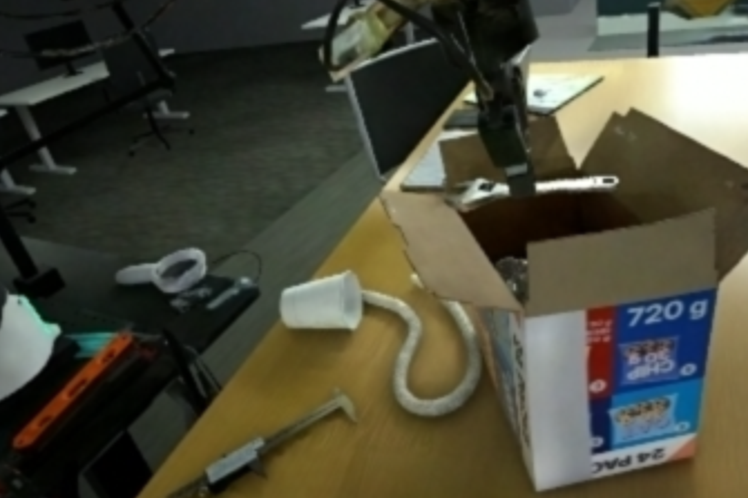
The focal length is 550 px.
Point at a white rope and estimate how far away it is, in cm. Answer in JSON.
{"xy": [474, 345], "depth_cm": 74.0}
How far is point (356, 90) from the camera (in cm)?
173.0
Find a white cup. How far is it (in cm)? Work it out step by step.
Pixel: (324, 298)
Edge pixels: (281, 300), (361, 300)
Span in pixels = 361 - 281 = 80 px
Physical span ≈ 12.7 cm
Distance = focal length · physical span / span in pixels = 550 · 12.7 / 80 = 87.3 cm
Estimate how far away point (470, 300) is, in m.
0.454
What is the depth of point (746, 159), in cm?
107.4
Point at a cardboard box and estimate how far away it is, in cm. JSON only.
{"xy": [577, 394], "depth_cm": 50.8}
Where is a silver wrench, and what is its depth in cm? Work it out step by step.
Pixel: (476, 195)
Edge pixels: (445, 203), (499, 185)
Span in pixels = √((499 - 445)² + (203 - 185)²) = 57 px
Physical span ≈ 5.3 cm
Distance = focal length · physical span / span in pixels = 550 · 5.3 / 57 = 51.1 cm
